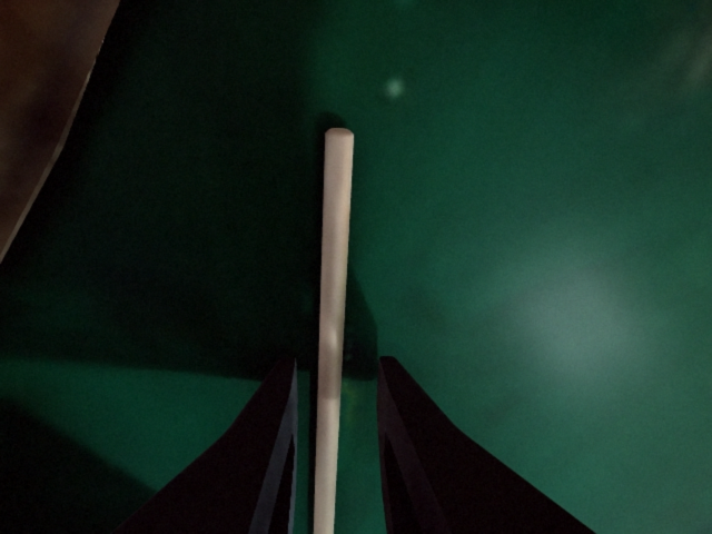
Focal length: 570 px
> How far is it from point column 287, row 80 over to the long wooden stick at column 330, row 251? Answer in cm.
Just about 3.1 cm.
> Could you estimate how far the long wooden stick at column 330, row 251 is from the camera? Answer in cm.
The camera is 10.4 cm from the long wooden stick at column 330, row 251.
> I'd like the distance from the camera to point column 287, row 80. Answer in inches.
3.8 in.
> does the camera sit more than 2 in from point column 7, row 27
yes
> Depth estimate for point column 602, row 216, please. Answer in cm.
The camera is 11.0 cm from point column 602, row 216.
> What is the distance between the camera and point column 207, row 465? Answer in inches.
Point column 207, row 465 sits about 2.8 in away.
